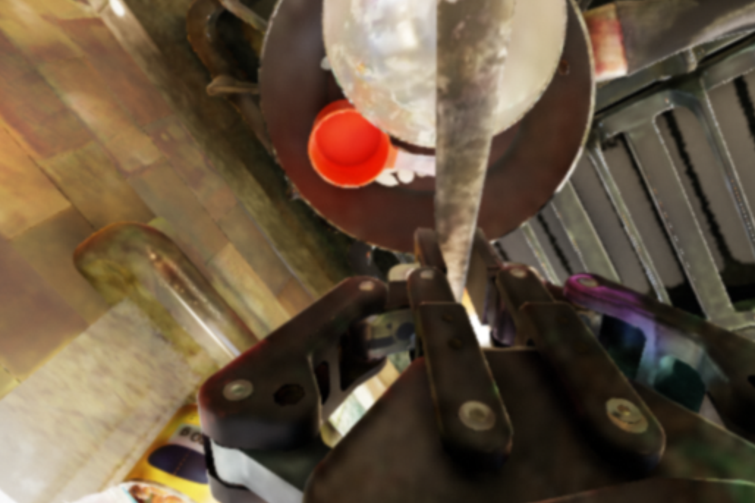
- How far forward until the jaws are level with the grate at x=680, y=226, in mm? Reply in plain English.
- Something like 134mm.
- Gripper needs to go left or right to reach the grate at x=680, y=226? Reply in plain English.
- For the grate at x=680, y=226, it's right.
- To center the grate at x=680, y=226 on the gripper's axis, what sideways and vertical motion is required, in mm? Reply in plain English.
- Shift 201mm to the right and 44mm down.
